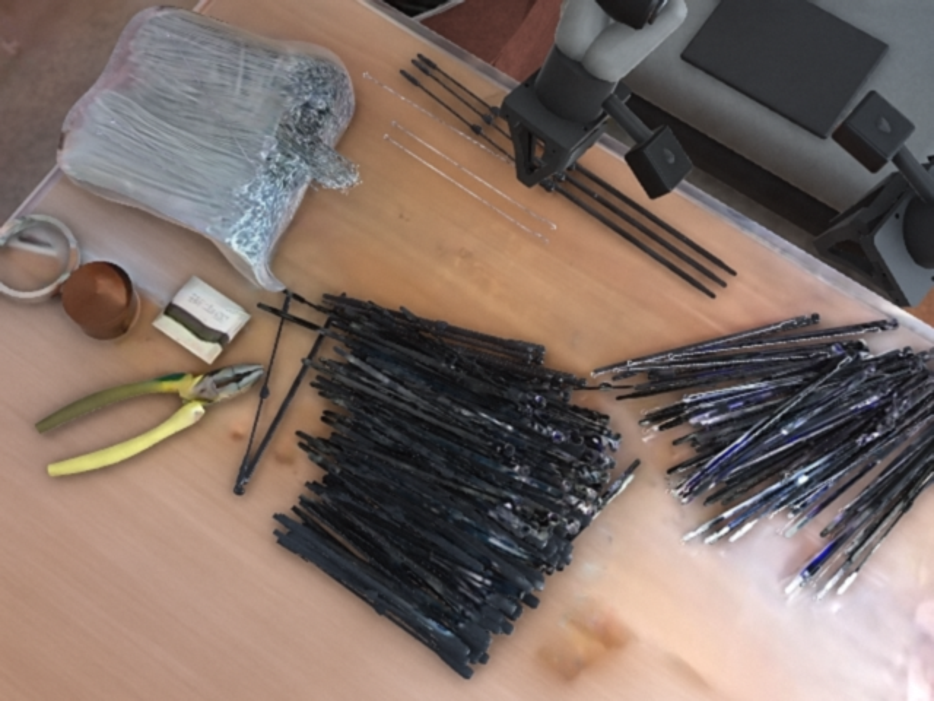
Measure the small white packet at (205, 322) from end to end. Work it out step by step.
Real span ~ 6.3 cm
Endpoints: (172, 299), (231, 340)
Span in the image = sqrt((231 - 172)**2 + (340 - 299)**2) = 72 px
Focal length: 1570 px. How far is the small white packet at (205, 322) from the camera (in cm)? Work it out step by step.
Depth = focal length * real span / span in the image = 1570 * 6.3 / 72 = 137.4 cm
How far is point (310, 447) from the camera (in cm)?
127.2
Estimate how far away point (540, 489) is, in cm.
123.2
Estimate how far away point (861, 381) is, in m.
1.26
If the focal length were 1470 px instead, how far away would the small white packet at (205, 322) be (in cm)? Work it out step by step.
Depth = focal length * real span / span in the image = 1470 * 6.3 / 72 = 128.6 cm
